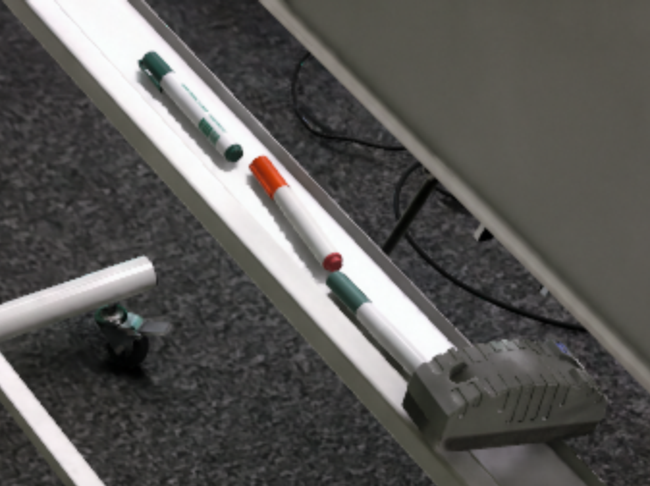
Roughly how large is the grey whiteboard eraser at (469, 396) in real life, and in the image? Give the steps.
Real size ≈ 13.8 cm
Edges: (401, 404), (595, 383)
Size in the image = sqrt((595 - 401)^2 + (404 - 383)^2) = 195 px
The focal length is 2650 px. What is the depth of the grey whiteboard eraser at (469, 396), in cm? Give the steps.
Depth = focal length * real size / size in the image = 2650 * 13.8 / 195 = 187.5 cm
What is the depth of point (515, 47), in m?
1.64
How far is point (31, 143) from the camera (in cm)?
317.3
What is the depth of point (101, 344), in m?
2.92
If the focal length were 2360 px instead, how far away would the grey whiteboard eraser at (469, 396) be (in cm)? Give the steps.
Depth = focal length * real size / size in the image = 2360 * 13.8 / 195 = 167.0 cm
